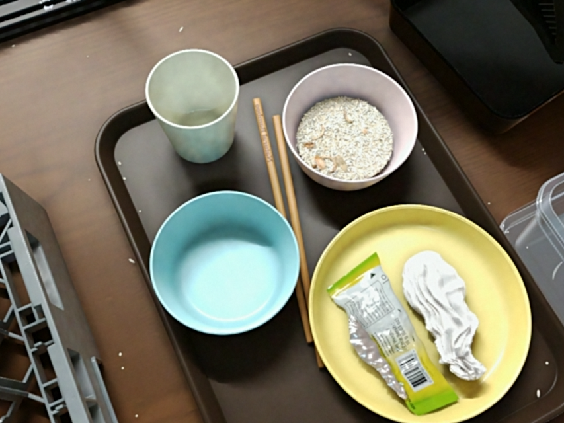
the crumpled white napkin at (432, 286) depth value = 496 millimetres
the grey dishwasher rack at (78, 357) z-depth = 438 millimetres
range to the blue bowl at (210, 251) = 527 millimetres
distance from camera to the rice at (352, 151) = 551 millimetres
real distance the spot at pixel (264, 240) to the crumpled white napkin at (432, 286) = 148 millimetres
the grey dishwasher rack at (78, 357) / the rice at (352, 151) distance = 290 millimetres
